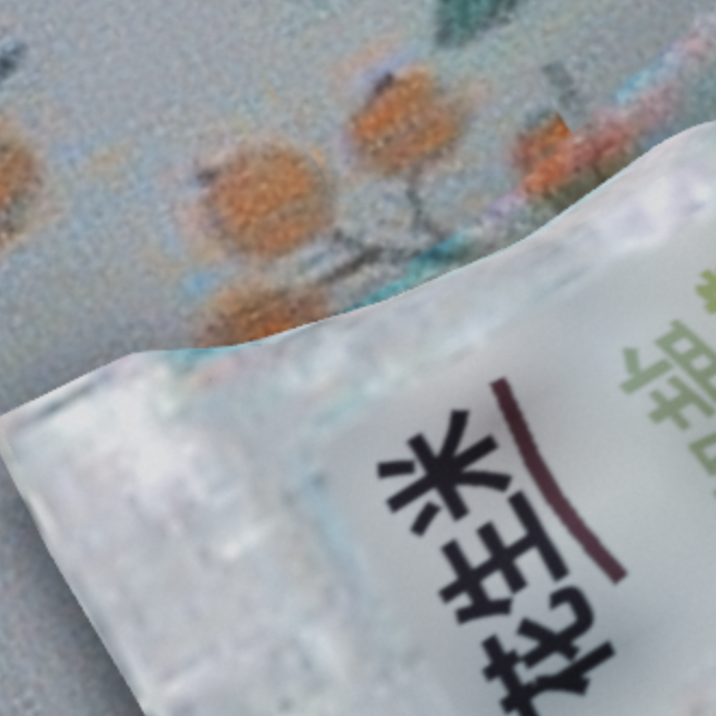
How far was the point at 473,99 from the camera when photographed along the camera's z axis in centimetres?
61.4

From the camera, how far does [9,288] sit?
0.61 meters

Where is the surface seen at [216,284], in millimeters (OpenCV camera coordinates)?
(-24, -13, 610)

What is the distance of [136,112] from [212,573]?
9.4 cm

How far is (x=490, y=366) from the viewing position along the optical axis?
0.56 m

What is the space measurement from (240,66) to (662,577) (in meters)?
0.13

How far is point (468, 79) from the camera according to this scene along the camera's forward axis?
0.61 meters

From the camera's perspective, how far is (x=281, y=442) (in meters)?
0.57

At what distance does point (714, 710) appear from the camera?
1.795 ft

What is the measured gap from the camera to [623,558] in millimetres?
548

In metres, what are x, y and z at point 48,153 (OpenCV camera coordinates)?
(-0.053, -0.035, 0.621)

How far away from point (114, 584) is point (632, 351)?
0.09 m

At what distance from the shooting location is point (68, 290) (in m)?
0.61

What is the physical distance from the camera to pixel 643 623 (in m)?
0.55

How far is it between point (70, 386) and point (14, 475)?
0.056 ft

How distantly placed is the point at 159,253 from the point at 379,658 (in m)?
0.09

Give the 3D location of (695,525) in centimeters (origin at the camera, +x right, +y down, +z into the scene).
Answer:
(5.1, 2.5, 54.6)
